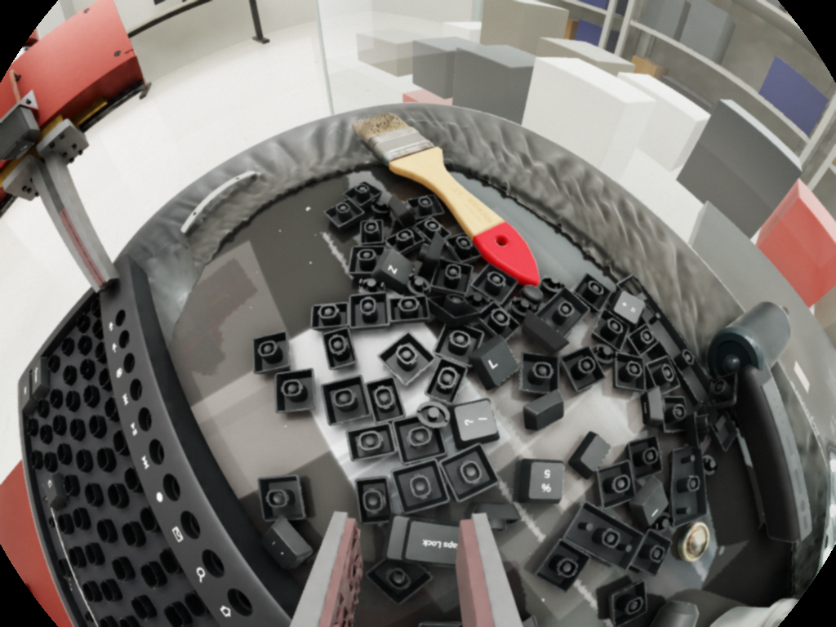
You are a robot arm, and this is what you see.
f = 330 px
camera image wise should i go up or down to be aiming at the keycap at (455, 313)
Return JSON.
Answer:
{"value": "up"}
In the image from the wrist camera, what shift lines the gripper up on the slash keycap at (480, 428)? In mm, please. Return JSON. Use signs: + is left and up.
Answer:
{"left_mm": -25, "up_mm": 10}
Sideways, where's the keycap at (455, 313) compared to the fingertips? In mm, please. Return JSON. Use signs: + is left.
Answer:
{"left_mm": -18}
